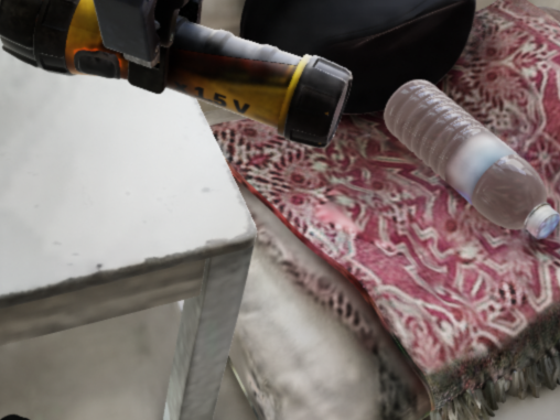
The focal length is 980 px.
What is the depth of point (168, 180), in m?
0.641
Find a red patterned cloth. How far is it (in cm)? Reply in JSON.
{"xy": [510, 324], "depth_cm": 78.5}
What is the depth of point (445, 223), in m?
0.844
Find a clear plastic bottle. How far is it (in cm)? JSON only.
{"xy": [497, 195], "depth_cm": 83.2}
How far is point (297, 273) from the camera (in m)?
0.808
